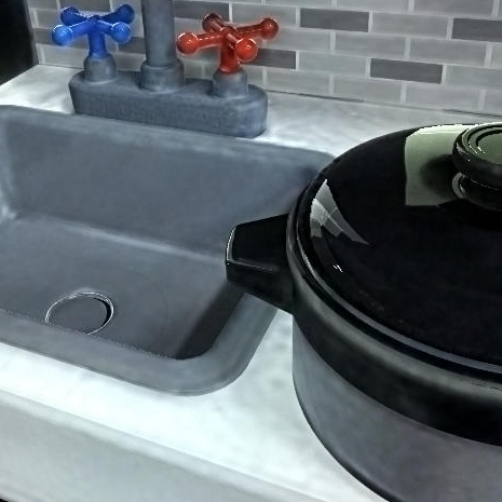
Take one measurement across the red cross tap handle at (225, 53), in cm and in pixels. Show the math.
Physical span ≈ 2.5 cm
Edge pixels: (224, 71), (228, 25)
Apparent span = √((228 - 224)² + (71 - 25)²) = 46 px
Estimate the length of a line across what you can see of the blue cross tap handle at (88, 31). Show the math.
Physical span ≈ 4.6 cm
Edge pixels: (51, 33), (130, 29)
Apparent span = √((130 - 51)² + (33 - 29)²) = 79 px
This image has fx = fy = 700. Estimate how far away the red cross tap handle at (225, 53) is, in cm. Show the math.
Depth = focal length × physical span / apparent span = 700 × 2.5 / 46 = 38.0 cm
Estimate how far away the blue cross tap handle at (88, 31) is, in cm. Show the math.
Depth = focal length × physical span / apparent span = 700 × 4.6 / 79 = 40.8 cm
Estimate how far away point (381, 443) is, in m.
0.186
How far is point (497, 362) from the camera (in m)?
0.156
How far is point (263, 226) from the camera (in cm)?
22.6
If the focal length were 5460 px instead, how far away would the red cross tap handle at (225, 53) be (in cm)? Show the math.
Depth = focal length × physical span / apparent span = 5460 × 2.5 / 46 = 296.7 cm
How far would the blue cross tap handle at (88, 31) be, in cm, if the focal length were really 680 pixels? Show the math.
Depth = focal length × physical span / apparent span = 680 × 4.6 / 79 = 39.6 cm
